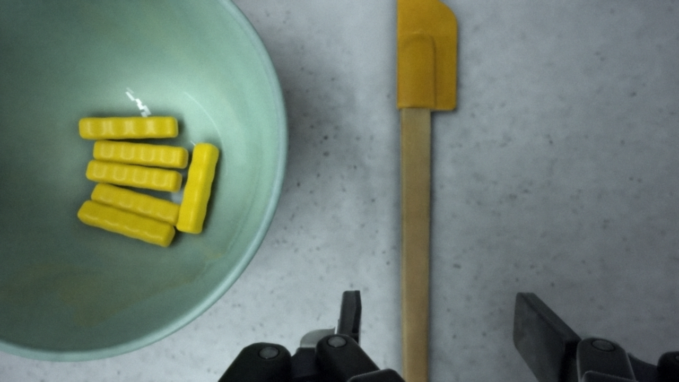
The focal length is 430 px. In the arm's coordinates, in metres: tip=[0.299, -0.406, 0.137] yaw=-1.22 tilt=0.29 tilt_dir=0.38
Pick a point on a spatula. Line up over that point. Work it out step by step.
Spatula: at (429, 88)
Where the gripper would land: (411, 286)
Gap right in the image ≈ 0.011 m
Gap up in the image ≈ 0.111 m
Image right, in the arm's axes = (cos(yaw), sin(yaw)) = (cos(-1.22), sin(-1.22)) = (0.344, -0.939)
Image up, in the arm's axes = (-sin(yaw), cos(yaw)) = (0.939, 0.344)
Move = gap right × image right + gap up × image up = 0.011 × (0.344, -0.939) + 0.111 × (0.939, 0.344) = (0.108, 0.028) m
Goal = tip + move = (0.299, -0.406) + (0.108, 0.028) = (0.407, -0.378) m
Distance to move = √(0.108² + 0.028²) = 0.112 m
Lined up before the move (within 0.02 m)? 0.112 ≥ 0.02, so no
